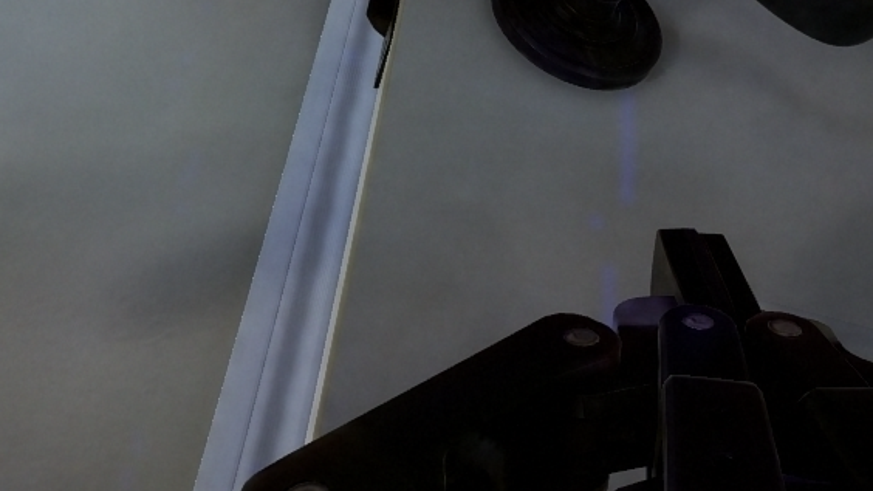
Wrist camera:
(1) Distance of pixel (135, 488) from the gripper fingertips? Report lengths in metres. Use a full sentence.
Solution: The separation between the fingertips and pixel (135, 488) measures 0.374 metres.
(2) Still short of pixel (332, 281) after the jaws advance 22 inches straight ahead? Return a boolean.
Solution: false
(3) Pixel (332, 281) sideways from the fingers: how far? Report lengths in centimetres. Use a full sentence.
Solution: In the left-right direction, pixel (332, 281) is displaced from the claw by 15.8 centimetres to the left.
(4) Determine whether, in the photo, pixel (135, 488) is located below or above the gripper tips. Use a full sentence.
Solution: In the photo, pixel (135, 488) is below the gripper tips.
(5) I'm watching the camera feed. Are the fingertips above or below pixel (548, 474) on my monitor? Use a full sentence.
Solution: The fingertips appear above pixel (548, 474) in the photo.
